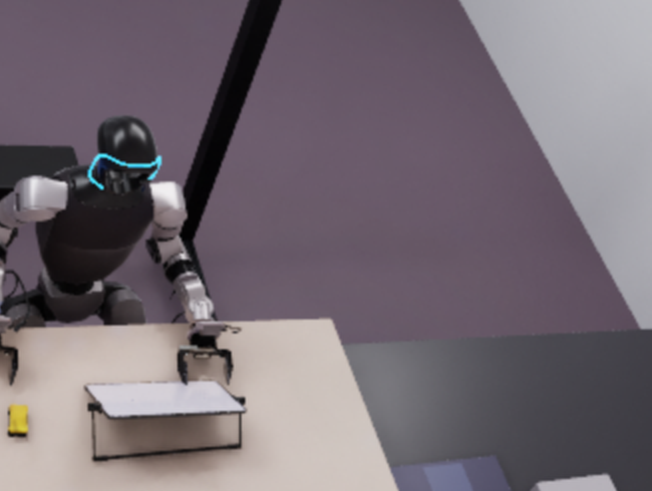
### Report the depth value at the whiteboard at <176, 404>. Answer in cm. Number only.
260

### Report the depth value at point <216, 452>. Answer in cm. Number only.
266

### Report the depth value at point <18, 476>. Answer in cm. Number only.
247

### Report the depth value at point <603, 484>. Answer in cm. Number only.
306

